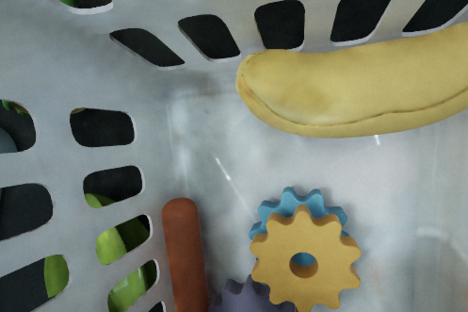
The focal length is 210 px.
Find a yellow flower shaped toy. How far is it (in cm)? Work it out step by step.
Pixel: (330, 253)
Endpoints: (268, 215), (340, 304)
Apparent size = √((340 - 268)² + (304 - 215)²) = 114 px
True size ≈ 5.3 cm
Distance from the camera = focal length × true size / apparent size = 210 × 5.3 / 114 = 9.8 cm
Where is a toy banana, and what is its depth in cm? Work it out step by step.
Pixel: (408, 85)
Endpoints: (394, 39), (411, 128)
Apparent size = √((411 - 394)² + (128 - 39)²) = 91 px
True size ≈ 3.1 cm
Distance from the camera = focal length × true size / apparent size = 210 × 3.1 / 91 = 7.2 cm
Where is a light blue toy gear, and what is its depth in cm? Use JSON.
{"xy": [316, 205], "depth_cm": 10.3}
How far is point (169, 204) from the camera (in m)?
0.110
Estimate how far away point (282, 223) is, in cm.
9.7
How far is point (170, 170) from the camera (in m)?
0.121
